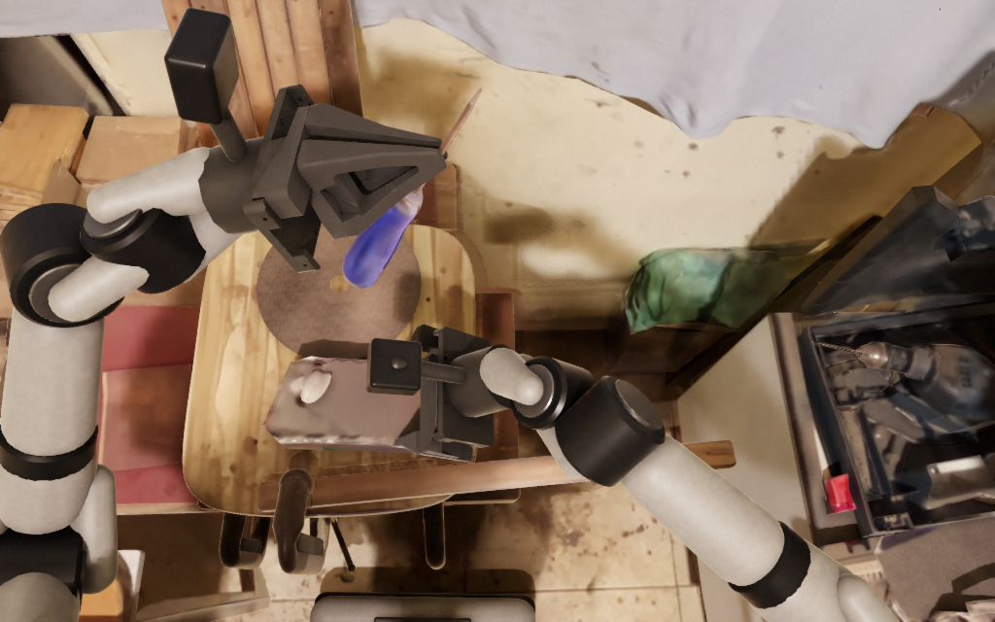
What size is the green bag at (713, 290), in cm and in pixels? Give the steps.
Physical span ≈ 33.1 cm
Endpoints: (628, 290), (784, 290)
Apparent span = 784 − 628 = 156 px
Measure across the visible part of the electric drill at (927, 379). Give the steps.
Physical span ≈ 11.8 cm
Endpoints: (904, 414), (952, 344)
Apparent span = √((952 − 904)² + (414 − 344)²) = 85 px
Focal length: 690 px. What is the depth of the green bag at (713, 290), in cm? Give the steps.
Depth = focal length × physical span / apparent span = 690 × 33.1 / 156 = 146.4 cm
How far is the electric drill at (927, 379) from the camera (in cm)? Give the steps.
Depth = focal length × physical span / apparent span = 690 × 11.8 / 85 = 95.8 cm
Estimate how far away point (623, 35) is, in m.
0.69
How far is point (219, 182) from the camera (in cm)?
41.0
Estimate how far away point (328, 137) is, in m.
0.40
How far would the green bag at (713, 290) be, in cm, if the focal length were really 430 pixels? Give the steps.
Depth = focal length × physical span / apparent span = 430 × 33.1 / 156 = 91.2 cm
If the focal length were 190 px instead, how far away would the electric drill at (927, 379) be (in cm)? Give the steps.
Depth = focal length × physical span / apparent span = 190 × 11.8 / 85 = 26.4 cm
